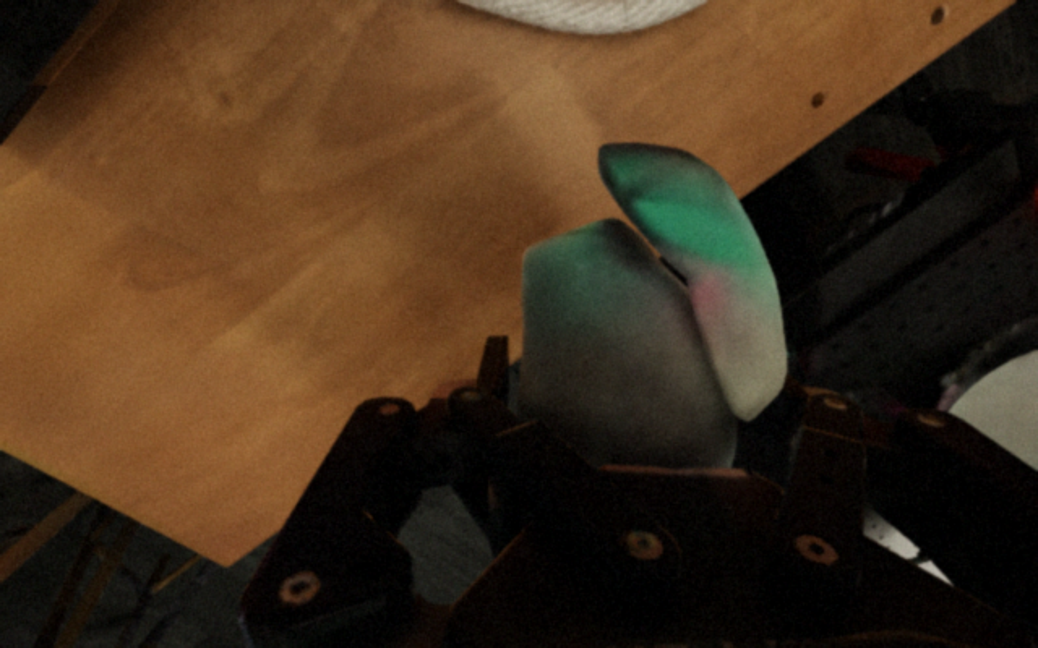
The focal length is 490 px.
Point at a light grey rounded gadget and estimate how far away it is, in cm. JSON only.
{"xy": [607, 373], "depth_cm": 11.5}
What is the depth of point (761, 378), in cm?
11.1
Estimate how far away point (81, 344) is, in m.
0.306
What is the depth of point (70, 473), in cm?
34.6
